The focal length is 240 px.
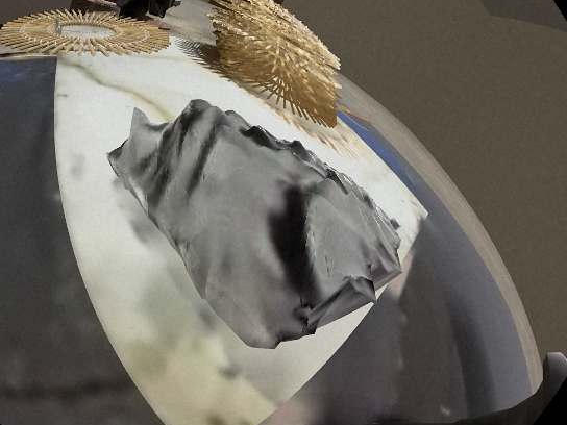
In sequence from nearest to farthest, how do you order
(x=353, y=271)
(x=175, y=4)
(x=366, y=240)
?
(x=353, y=271) → (x=366, y=240) → (x=175, y=4)

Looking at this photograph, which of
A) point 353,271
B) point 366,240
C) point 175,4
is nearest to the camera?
point 353,271

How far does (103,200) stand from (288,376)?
0.488ft

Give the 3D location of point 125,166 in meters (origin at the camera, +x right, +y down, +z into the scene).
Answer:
(-0.085, -0.024, 0.109)

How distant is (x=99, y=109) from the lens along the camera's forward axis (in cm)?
15.3

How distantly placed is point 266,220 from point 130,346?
0.281 feet

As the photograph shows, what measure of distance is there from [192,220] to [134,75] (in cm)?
24.5

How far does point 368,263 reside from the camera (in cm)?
9.2

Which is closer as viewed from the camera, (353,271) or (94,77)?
(353,271)

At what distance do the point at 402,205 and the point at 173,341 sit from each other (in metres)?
0.425

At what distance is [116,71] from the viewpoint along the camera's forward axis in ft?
0.657

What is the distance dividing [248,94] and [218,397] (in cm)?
38.3

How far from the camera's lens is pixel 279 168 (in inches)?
4.15

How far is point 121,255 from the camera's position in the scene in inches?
4.15

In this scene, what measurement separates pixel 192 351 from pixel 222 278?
0.051m

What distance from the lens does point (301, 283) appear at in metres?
0.087

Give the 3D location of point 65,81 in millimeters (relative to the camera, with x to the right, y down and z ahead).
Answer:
(-220, -130, 143)

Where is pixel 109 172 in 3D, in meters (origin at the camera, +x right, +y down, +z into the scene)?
(-0.115, -0.025, 0.129)

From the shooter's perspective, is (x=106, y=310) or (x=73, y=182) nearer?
(x=106, y=310)

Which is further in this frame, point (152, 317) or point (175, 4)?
point (175, 4)

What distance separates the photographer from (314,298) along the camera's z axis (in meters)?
0.084

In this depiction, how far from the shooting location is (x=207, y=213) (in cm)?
9.5

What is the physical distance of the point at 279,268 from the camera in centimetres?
8.7
